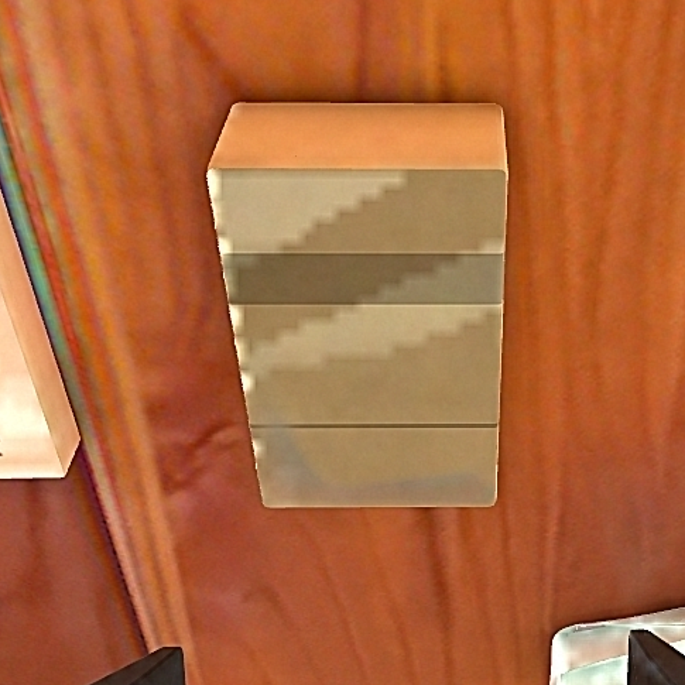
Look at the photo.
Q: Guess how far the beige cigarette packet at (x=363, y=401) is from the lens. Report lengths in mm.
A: Approx. 204 millimeters
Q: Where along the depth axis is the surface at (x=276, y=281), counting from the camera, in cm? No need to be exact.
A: Approx. 19 centimeters
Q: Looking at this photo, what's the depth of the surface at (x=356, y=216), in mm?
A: Approx. 175 millimeters
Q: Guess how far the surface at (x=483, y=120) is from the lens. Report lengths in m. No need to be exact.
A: Approx. 0.18 meters
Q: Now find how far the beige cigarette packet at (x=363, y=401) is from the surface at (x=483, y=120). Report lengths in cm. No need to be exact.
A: Approx. 6 centimeters
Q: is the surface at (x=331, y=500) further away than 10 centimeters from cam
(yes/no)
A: Yes
